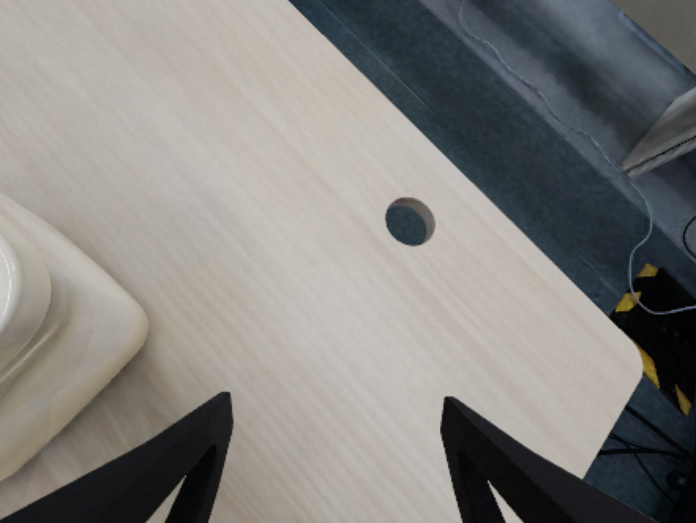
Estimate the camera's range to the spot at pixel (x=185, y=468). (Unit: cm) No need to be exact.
About 7 cm.
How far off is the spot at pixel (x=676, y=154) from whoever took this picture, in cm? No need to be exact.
About 113 cm.
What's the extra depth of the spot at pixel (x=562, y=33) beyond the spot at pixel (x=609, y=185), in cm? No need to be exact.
About 19 cm.
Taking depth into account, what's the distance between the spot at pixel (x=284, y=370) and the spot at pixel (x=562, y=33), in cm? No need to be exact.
About 184 cm.
